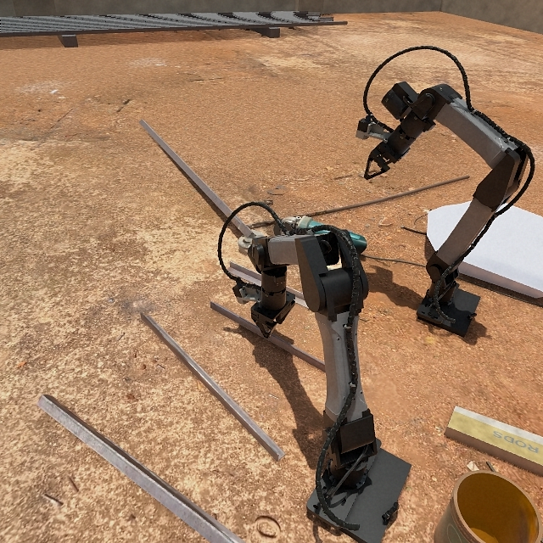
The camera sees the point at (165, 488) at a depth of 82.5 centimeters.
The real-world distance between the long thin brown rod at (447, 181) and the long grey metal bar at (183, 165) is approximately 111.1 centimeters.
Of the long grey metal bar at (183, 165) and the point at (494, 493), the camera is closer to the point at (494, 493).
